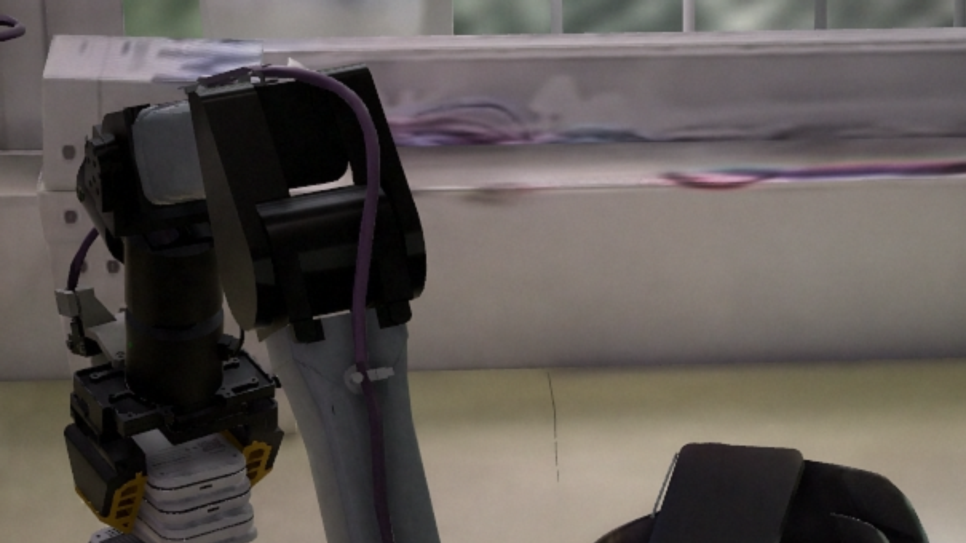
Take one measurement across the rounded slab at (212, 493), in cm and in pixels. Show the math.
Actual span ≈ 5.8 cm
Opposite edges: (150, 502), (248, 488)
Span in pixels = √((248 − 150)² + (502 − 488)²) = 99 px
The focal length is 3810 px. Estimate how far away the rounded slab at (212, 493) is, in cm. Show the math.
Depth = focal length × actual span ÷ span in pixels = 3810 × 5.8 ÷ 99 = 223.2 cm
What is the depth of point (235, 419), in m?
2.224
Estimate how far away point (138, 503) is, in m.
2.237
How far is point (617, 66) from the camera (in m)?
2.579
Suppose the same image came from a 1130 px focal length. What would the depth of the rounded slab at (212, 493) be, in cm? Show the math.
Depth = focal length × actual span ÷ span in pixels = 1130 × 5.8 ÷ 99 = 66.2 cm
